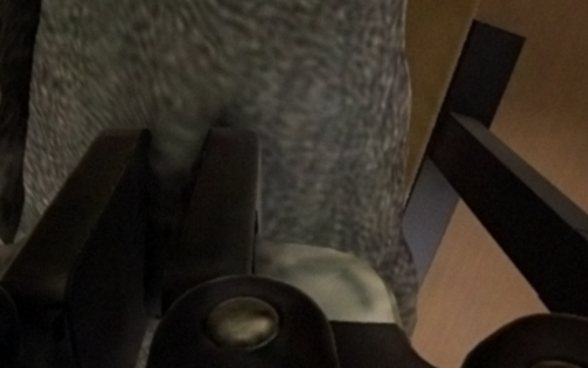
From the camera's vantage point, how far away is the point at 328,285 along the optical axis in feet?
0.17

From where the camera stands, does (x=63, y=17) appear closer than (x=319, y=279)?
No

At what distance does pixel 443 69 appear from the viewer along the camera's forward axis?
18.01 inches

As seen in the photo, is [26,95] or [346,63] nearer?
[346,63]

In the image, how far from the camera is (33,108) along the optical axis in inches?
4.38

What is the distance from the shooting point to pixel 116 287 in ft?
0.20

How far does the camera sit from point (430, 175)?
3.014 feet

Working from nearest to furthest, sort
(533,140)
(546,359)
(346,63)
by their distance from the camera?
1. (546,359)
2. (346,63)
3. (533,140)

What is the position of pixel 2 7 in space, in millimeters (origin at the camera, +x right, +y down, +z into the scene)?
(-81, -49, 153)

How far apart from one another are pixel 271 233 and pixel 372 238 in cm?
2.2

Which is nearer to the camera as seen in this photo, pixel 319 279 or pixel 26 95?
pixel 319 279

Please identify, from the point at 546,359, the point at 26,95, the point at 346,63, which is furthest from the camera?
the point at 26,95

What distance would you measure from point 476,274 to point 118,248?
3.706 feet

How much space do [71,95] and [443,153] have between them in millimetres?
799

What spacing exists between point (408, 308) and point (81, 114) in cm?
6.8

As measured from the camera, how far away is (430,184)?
3.033ft

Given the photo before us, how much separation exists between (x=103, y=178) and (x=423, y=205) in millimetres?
906

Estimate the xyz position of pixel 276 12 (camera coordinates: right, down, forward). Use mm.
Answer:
(-3, -25, 84)

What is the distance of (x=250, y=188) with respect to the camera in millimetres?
62

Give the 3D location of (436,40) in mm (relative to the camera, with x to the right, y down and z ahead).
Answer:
(110, -111, 443)

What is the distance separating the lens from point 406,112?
97mm

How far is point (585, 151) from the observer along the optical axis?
1.03 metres
